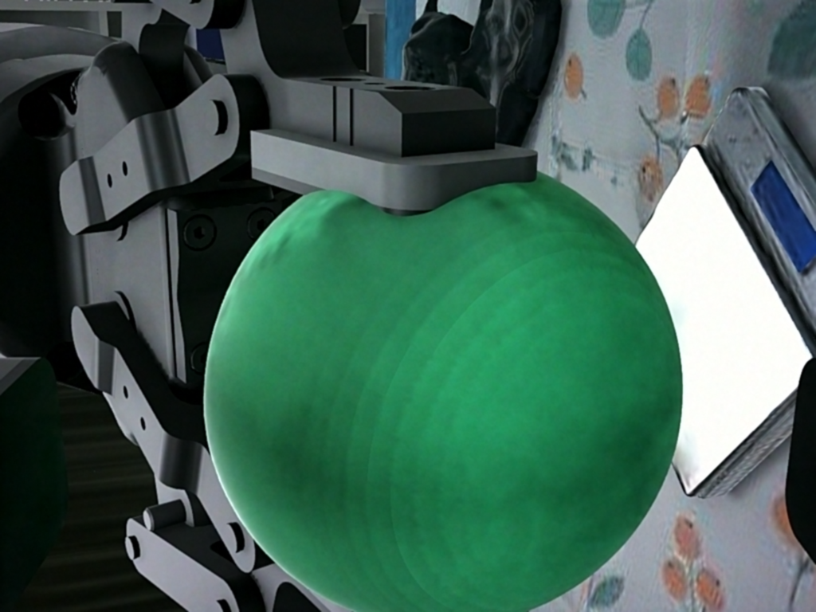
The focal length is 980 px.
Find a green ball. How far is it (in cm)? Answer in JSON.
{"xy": [455, 387], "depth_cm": 10.1}
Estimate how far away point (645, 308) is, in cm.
11.3
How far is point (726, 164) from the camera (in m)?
0.344
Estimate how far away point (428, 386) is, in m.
0.101
